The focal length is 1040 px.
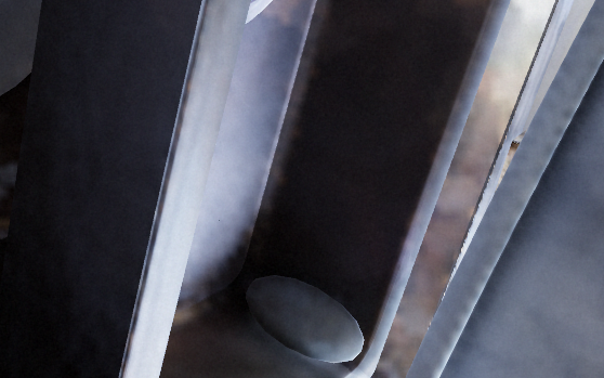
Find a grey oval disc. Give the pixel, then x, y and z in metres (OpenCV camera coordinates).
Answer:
(328, 323), at (0.013, 0.068, 0.525)

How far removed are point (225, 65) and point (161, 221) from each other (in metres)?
0.051

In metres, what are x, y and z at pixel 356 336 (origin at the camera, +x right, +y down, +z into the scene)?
(0.028, 0.075, 0.527)

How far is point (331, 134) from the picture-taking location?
528 millimetres

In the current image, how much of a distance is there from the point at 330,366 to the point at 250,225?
0.280 ft

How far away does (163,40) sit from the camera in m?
0.318

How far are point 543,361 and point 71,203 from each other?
27.0cm

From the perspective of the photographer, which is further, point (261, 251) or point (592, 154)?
point (261, 251)

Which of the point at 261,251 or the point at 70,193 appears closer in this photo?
the point at 70,193

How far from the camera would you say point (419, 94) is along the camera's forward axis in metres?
0.499

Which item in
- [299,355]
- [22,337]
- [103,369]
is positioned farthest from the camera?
[299,355]

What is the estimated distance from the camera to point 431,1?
0.483 metres

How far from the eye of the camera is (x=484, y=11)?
0.473 meters

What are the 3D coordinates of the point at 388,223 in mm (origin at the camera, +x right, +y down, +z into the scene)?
(43, 18, 527)

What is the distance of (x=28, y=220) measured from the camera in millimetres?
378

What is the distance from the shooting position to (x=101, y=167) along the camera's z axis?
348 mm

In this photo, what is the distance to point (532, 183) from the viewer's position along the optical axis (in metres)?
0.102

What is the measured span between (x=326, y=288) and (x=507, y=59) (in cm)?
15.1
